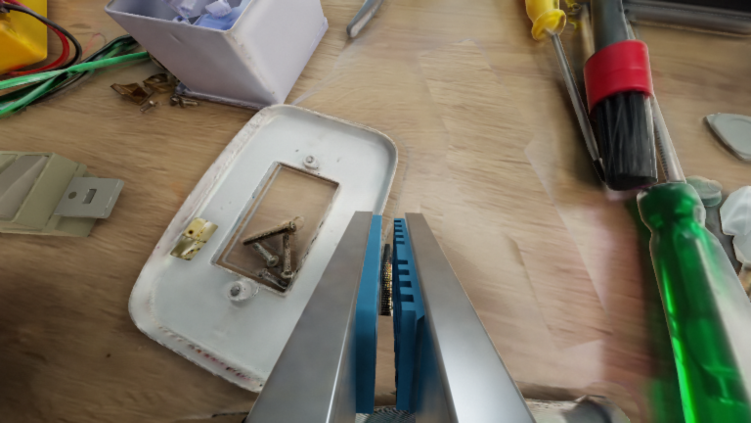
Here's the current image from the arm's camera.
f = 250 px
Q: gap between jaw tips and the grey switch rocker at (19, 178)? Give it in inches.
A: 6.1 in.
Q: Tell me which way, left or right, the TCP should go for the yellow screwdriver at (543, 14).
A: Right.
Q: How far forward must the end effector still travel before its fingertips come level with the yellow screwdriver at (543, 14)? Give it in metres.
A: 0.109 m.
